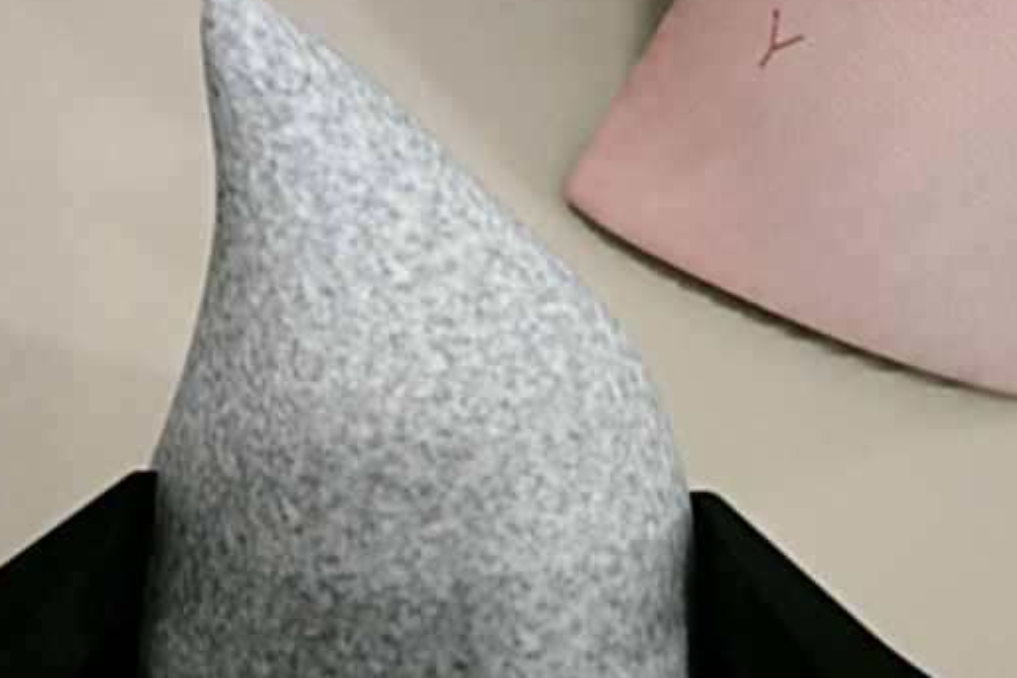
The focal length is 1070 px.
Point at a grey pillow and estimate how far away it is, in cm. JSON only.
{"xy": [366, 503], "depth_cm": 8.7}
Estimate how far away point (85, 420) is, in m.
0.51
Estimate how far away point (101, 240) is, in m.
0.54
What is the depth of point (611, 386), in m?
0.10
